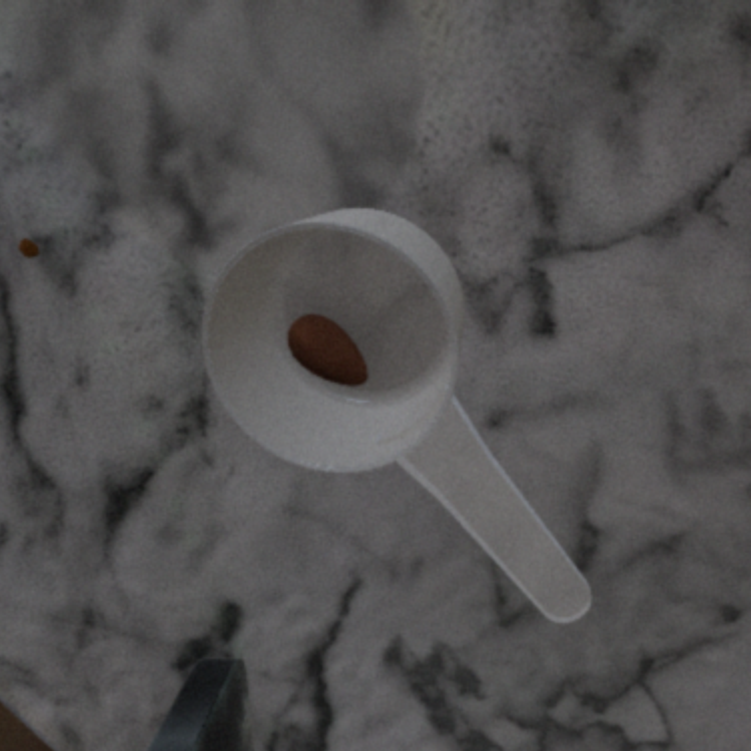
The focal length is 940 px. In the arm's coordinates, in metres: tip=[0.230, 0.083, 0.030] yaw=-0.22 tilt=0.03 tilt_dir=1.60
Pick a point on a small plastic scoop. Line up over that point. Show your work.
Small plastic scoop: pixel (393, 309)
Going straight down, the gripper lands at: (527, 546)
Offset right in the image ~ -0.029 m
Offset up in the image ~ 0.045 m
Image right, in the arm's axes = (cos(yaw), sin(yaw)) = (cos(-0.22), sin(-0.22)) = (0.976, -0.218)
Image up, in the arm's axes = (-sin(yaw), cos(yaw)) = (0.218, 0.976)
Move = offset right * image right + offset up * image up = -0.029 * (0.976, -0.218) + 0.045 * (0.218, 0.976) = (-0.018, 0.050) m
New position = tip + move = (0.230, 0.083) + (-0.018, 0.050) = (0.212, 0.133) m
Distance to move = sqrt((-0.018)**2 + 0.050**2) = 0.053 m
Already lined up (within 0.02 m)? 0.053 >= 0.02, so no
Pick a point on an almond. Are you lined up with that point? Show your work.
Almond: pixel (319, 343)
Going straight down, the gripper lands at: (527, 546)
Offset right in the image ~ -0.046 m
Offset up in the image ~ 0.039 m
Image right, in the arm's axes = (cos(yaw), sin(yaw)) = (cos(-0.22), sin(-0.22)) = (0.976, -0.218)
Image up, in the arm's axes = (-sin(yaw), cos(yaw)) = (0.218, 0.976)
Move = offset right * image right + offset up * image up = -0.046 * (0.976, -0.218) + 0.039 * (0.218, 0.976) = (-0.036, 0.048) m
New position = tip + move = (0.230, 0.083) + (-0.036, 0.048) = (0.194, 0.131) m
Distance to move = sqrt((-0.036)**2 + 0.048**2) = 0.060 m
Lined up (within 0.02 m)? 0.060 >= 0.02, so no
